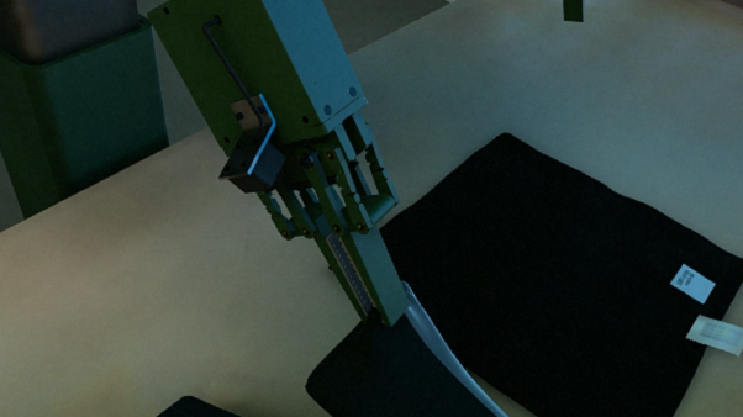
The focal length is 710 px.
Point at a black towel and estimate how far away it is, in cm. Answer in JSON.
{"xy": [626, 330], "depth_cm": 64.6}
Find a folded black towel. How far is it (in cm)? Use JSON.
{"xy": [395, 376], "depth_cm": 46.4}
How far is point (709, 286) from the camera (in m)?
0.697
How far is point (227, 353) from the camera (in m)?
0.592
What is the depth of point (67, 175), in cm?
75.4
